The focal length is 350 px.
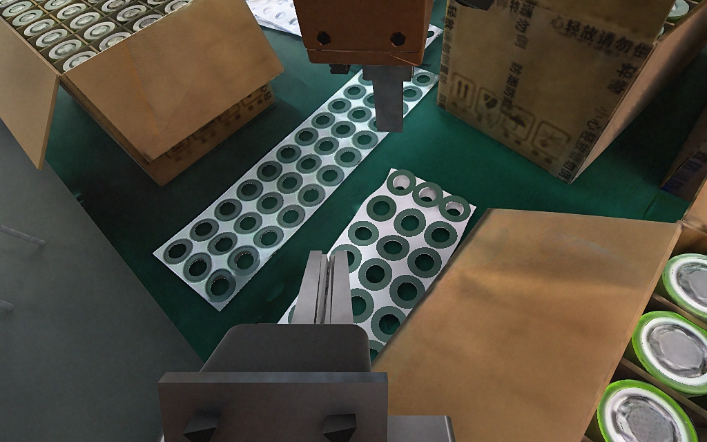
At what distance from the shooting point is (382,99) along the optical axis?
0.660 feet

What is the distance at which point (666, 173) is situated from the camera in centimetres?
36.2

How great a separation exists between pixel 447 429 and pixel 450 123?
1.345 feet

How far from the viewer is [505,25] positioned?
1.034ft

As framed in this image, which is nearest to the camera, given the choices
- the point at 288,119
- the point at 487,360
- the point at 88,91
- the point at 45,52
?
the point at 487,360

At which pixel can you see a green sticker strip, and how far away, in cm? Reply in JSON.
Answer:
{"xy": [271, 222], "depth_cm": 38.4}

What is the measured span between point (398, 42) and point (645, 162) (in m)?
0.385

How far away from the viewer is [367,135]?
0.439 metres

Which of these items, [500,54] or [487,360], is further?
[500,54]

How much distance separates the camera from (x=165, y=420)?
0.042m

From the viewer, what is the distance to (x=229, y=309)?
33.7 centimetres

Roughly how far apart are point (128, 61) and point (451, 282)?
345 millimetres

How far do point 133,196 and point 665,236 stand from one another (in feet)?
1.612

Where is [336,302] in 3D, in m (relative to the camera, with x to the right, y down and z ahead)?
(-0.005, 0.026, 0.113)

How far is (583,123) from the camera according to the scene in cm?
31.3

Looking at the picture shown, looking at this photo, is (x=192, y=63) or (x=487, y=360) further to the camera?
(x=192, y=63)

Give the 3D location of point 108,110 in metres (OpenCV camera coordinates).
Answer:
(-0.224, -0.101, 0.323)

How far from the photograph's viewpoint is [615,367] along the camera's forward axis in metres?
0.137

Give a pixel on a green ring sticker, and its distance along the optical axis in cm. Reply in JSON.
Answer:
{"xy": [426, 205], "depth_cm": 36.4}
